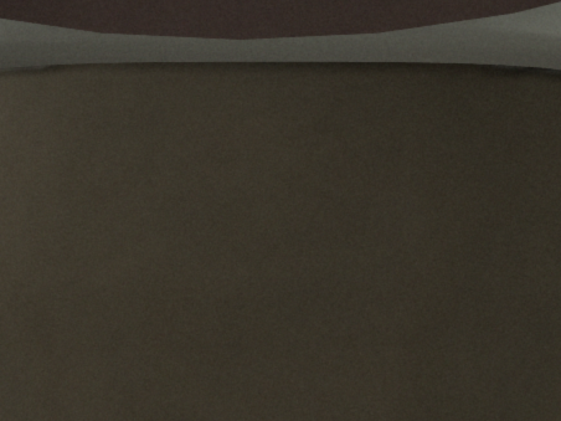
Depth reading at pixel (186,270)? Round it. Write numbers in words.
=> Seven centimetres.
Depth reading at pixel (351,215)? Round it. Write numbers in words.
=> Seven centimetres.
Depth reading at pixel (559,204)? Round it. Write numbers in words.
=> Seven centimetres.
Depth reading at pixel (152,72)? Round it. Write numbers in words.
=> Seven centimetres.
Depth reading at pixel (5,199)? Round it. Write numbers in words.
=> Seven centimetres.
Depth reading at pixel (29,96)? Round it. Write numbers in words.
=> Seven centimetres.
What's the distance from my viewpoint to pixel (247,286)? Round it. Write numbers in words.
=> Seven centimetres.
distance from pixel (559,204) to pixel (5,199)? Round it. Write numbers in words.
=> Four centimetres.
